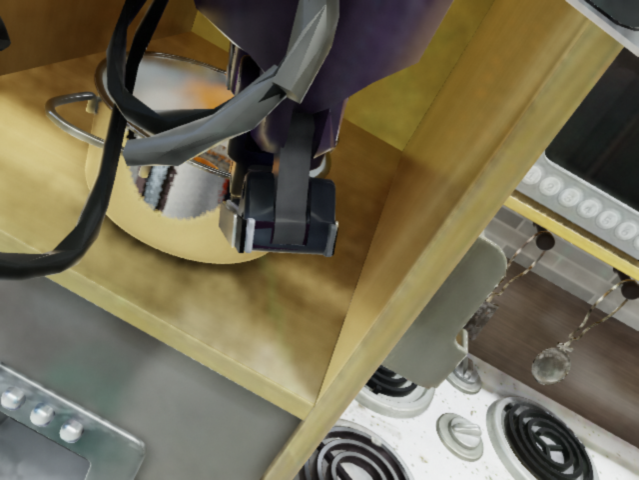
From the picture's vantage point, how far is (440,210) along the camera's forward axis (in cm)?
20.6

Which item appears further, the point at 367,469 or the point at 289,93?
the point at 367,469

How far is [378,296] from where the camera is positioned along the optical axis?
23.4cm

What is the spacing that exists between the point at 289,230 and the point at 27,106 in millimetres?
251

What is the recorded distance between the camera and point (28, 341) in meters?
0.274

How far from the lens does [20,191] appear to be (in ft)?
0.857

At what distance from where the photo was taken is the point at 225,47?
1.849 ft

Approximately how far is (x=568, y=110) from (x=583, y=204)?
0.878 feet

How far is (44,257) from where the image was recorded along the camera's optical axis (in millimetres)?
86

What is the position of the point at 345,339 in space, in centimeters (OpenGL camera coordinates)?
(1.3, -4.8, -25.7)

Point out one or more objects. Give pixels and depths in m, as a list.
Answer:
- hob knob [457,429]: 0.525 m
- hanging oval utensil [554,371]: 0.582 m

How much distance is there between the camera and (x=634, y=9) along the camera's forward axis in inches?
2.82

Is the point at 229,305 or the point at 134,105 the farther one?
the point at 229,305

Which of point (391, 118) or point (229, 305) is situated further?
point (391, 118)

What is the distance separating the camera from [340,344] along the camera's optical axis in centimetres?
26.3

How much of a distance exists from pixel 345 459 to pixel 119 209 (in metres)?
0.291

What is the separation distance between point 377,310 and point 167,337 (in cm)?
9.7

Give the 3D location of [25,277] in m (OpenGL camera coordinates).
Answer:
(-0.046, -0.006, -0.083)
